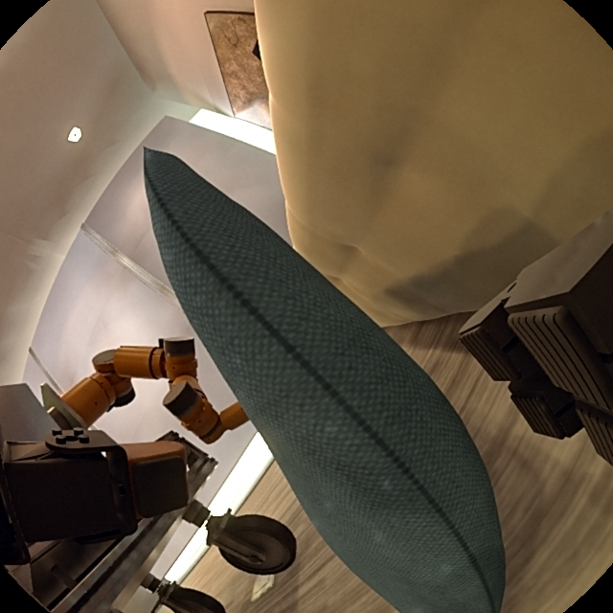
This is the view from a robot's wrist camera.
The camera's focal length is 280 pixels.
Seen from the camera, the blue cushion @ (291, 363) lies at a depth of 0.099 metres.
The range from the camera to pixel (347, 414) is 0.099 metres.
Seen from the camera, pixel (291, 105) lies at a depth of 0.169 metres.
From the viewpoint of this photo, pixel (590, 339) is 0.023 metres away.
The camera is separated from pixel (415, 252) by 0.274 metres.
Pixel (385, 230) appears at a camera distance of 0.274 metres.
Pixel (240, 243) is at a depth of 0.106 metres.
